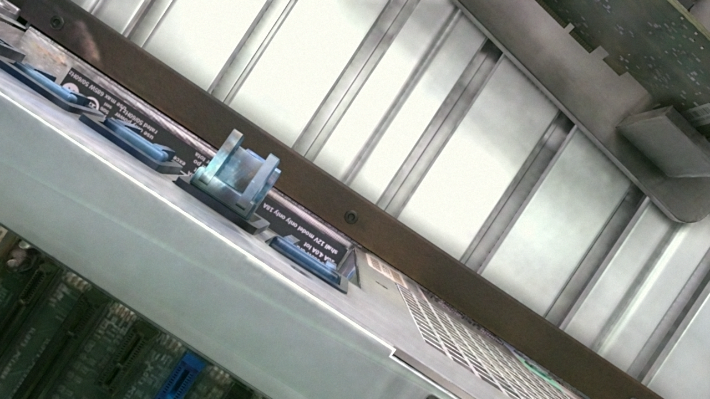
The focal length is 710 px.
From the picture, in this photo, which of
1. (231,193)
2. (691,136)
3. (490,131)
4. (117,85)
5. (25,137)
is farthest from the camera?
(490,131)

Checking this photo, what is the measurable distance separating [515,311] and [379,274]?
73 millimetres

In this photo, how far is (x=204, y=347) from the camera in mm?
105

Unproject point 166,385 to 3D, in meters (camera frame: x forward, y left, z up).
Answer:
(0.245, 0.065, -0.064)

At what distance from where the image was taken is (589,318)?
280 millimetres

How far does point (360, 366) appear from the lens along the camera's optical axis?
105 millimetres

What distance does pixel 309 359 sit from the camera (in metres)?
0.105

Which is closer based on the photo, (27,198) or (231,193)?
(27,198)

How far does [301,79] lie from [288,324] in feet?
0.607

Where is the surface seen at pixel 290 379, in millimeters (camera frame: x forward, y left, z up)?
(105, 10, -27)

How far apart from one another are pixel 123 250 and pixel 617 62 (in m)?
0.196

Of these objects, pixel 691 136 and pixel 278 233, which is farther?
pixel 278 233

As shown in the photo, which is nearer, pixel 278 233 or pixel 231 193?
pixel 231 193

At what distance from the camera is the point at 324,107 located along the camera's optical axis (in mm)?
290

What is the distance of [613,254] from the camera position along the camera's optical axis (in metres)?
0.280

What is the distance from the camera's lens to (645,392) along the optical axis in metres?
0.260

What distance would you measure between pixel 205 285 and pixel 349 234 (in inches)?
6.08

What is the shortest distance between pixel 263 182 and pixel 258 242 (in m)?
0.012

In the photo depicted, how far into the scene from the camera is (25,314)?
249 millimetres

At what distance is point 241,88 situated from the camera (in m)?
0.278

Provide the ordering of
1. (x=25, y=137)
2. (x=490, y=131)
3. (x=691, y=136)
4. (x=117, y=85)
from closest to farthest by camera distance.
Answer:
(x=25, y=137) → (x=691, y=136) → (x=117, y=85) → (x=490, y=131)

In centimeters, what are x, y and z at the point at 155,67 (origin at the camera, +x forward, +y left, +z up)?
(25.7, 7.3, 4.8)

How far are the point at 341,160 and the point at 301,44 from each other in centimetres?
4.8
